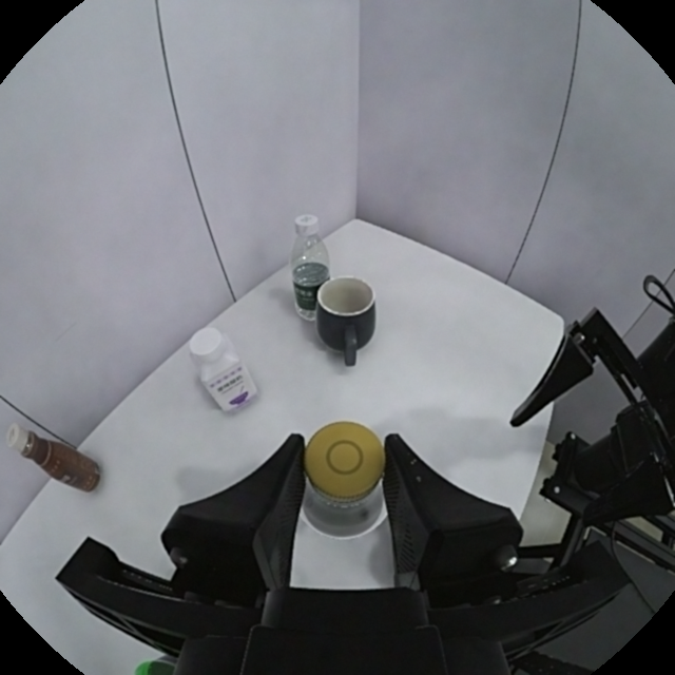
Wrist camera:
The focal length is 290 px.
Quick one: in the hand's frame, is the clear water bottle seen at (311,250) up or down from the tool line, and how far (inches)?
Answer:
4.0 inches up
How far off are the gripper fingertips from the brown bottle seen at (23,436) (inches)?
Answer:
Approx. 15.0 inches
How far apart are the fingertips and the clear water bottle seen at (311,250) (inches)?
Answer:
Approx. 12.4 inches
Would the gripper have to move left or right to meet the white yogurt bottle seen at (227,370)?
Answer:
Left
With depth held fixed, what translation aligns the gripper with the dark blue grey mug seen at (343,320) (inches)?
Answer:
0.1 inches left and 0.4 inches up
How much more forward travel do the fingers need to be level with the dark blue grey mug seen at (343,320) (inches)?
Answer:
Approx. 10.7 inches
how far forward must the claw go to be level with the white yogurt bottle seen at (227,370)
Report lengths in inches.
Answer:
Approx. 7.7 inches
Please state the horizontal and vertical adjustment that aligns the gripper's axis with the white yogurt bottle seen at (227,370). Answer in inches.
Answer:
5.3 inches left and 1.4 inches down
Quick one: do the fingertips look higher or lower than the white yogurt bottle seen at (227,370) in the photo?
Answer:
Lower
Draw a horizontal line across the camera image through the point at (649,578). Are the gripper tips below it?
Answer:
No
